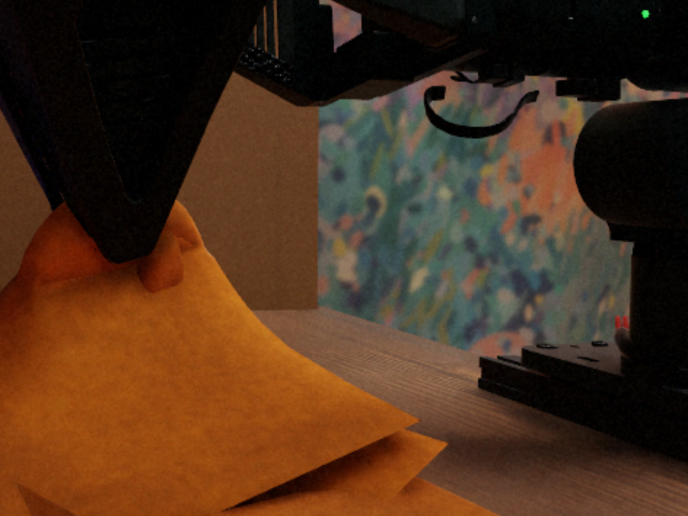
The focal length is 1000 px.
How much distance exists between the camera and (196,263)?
24.5cm

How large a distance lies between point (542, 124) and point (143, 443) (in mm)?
1090

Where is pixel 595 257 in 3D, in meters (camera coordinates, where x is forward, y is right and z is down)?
(1.278, 0.318, -0.003)

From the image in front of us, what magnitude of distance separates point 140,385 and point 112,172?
46mm

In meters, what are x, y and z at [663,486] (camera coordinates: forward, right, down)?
(0.433, 0.134, 0.095)

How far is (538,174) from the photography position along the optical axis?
1.228 metres

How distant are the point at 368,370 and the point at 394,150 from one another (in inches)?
20.11

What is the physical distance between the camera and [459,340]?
1.194 metres

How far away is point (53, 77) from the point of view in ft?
0.637

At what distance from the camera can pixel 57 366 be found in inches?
8.31

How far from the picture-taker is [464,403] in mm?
578

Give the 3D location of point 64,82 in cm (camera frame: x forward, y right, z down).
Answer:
(19.7, -5.6, -3.5)

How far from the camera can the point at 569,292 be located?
1.263 metres

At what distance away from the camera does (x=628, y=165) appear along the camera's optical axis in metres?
0.463

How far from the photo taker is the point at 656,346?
0.479 meters

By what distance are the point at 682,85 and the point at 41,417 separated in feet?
1.272
